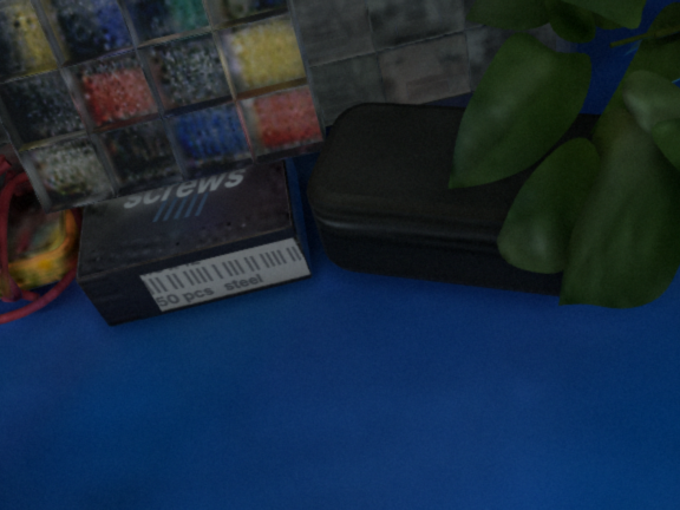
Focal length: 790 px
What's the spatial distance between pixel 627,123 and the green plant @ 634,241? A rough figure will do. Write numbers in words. Five centimetres.
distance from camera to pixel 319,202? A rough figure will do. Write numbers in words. Forty-seven centimetres.
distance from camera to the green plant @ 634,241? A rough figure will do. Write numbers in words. Thirty-three centimetres.
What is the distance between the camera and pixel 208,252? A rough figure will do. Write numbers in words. Forty-nine centimetres.
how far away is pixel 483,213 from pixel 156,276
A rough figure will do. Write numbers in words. Twenty-one centimetres.
